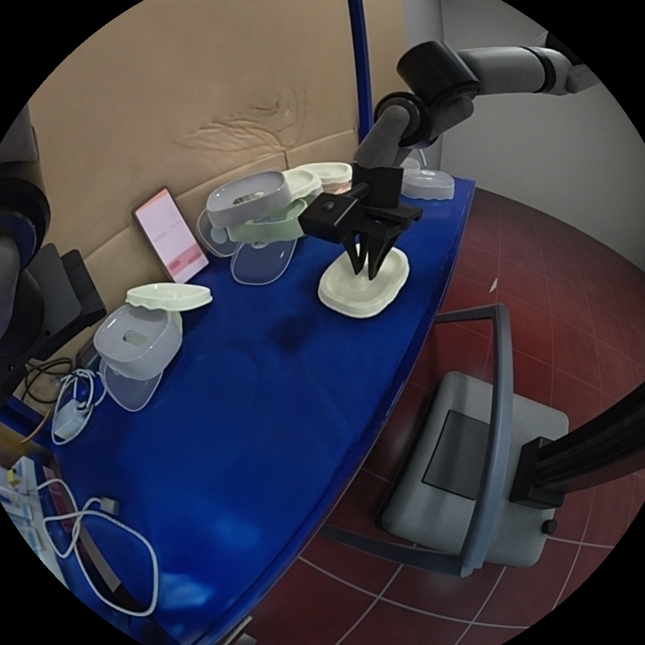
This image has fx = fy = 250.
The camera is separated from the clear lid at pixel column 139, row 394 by 23 cm.
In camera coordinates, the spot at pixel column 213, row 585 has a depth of 12 cm.
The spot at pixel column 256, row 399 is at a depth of 24 cm.
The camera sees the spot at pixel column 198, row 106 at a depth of 28 cm.
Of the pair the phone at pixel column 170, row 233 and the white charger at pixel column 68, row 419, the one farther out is the phone.
